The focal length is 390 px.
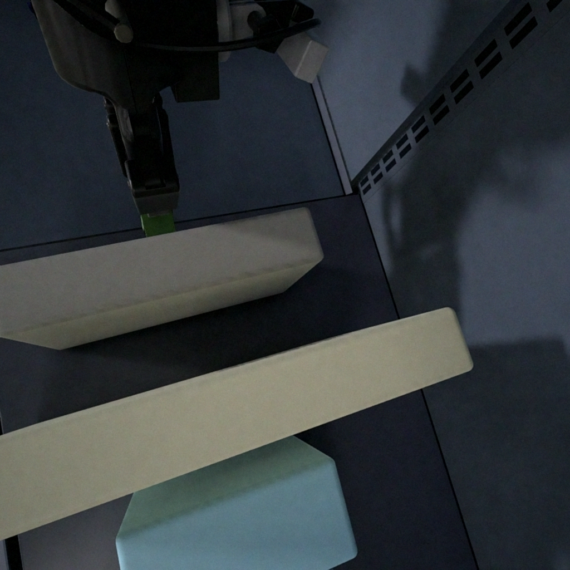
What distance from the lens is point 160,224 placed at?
313 millimetres

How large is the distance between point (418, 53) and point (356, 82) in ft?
0.301

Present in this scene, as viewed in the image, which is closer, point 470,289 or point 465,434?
point 470,289

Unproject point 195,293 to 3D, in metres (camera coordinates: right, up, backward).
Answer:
(-0.058, -0.006, -0.256)

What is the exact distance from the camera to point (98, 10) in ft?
0.497

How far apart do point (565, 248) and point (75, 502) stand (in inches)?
10.76

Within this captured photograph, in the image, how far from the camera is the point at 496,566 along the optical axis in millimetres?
344

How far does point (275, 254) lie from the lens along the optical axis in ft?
0.856

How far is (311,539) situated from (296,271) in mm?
165

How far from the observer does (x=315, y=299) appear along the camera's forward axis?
386mm

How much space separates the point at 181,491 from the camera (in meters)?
0.235

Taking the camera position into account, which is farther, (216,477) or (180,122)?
(180,122)

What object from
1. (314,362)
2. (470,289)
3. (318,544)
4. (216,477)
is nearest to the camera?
(314,362)

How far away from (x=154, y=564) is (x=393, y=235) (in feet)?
1.040

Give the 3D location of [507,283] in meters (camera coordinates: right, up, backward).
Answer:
(0.153, 0.001, -0.270)

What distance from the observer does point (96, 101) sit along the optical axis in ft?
1.229

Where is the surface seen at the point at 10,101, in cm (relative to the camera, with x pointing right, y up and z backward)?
(-24.7, 16.5, -35.5)

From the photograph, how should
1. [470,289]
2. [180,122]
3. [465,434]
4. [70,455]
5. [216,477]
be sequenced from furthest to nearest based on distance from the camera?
1. [180,122]
2. [465,434]
3. [470,289]
4. [216,477]
5. [70,455]

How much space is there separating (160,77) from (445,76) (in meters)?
0.193

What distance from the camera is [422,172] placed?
32.7 centimetres

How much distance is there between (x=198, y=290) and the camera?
0.250 metres

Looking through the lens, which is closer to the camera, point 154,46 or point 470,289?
point 154,46

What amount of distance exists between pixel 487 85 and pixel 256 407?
0.799ft
